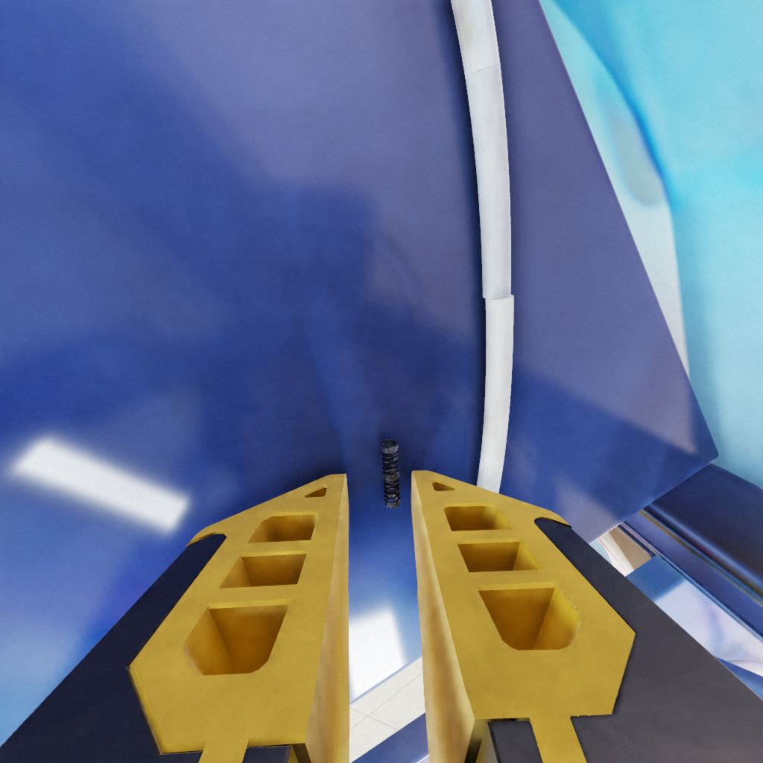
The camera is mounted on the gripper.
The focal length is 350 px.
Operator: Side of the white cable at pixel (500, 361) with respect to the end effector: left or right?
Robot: right
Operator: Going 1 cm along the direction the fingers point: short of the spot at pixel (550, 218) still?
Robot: yes
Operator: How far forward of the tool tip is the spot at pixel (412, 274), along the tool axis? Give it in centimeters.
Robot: ~1.2 cm
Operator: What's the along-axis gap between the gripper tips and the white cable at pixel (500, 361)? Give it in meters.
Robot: ~0.007 m
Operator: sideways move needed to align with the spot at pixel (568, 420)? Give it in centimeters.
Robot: 5.7 cm to the right
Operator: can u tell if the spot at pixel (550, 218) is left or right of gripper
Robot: right
